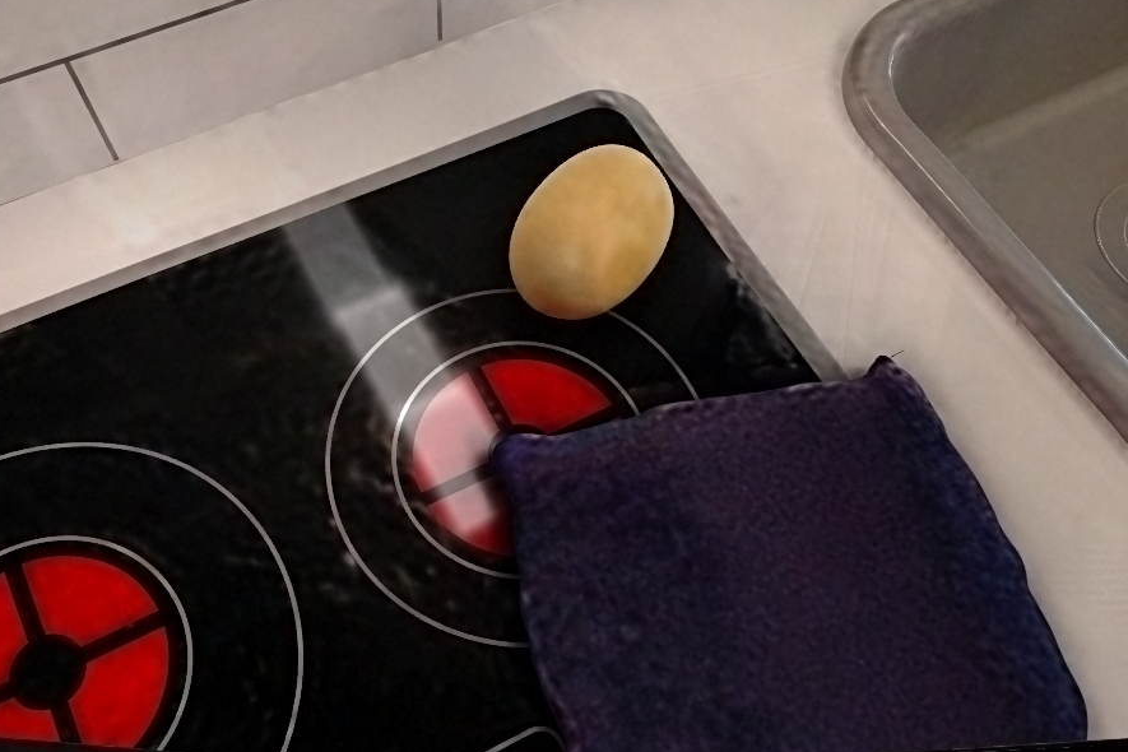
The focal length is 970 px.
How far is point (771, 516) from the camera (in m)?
0.21
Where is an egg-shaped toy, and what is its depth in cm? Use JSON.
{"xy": [575, 210], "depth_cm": 21.1}
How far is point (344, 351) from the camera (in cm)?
23.2
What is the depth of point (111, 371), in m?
0.23
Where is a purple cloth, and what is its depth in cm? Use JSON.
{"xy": [690, 658], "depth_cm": 19.6}
